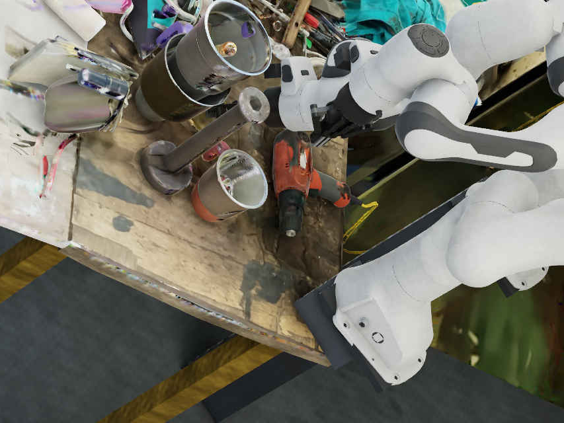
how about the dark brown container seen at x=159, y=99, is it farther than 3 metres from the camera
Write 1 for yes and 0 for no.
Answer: 1
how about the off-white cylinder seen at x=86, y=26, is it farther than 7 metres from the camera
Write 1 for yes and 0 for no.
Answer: 0
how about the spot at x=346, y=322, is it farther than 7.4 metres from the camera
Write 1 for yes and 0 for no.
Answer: 0
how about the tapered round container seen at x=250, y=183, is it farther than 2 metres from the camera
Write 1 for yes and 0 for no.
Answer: 1
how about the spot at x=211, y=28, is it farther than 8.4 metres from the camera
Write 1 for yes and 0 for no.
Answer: 0
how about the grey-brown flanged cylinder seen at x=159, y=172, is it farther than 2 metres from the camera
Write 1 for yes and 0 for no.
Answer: 1
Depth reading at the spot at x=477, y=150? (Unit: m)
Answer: Close to 4.07 metres.
